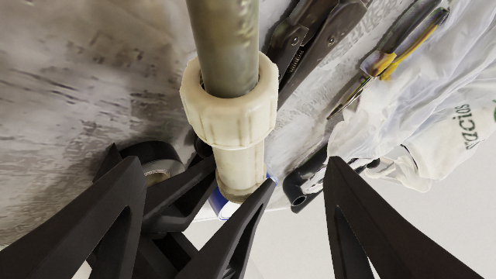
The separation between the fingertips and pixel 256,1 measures 5 cm.
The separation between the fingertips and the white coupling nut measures 2 cm.
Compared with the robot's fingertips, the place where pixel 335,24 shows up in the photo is higher.
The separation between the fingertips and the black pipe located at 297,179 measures 36 cm.
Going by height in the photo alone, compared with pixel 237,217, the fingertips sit higher.
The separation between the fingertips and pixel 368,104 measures 27 cm.
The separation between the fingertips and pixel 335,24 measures 16 cm.
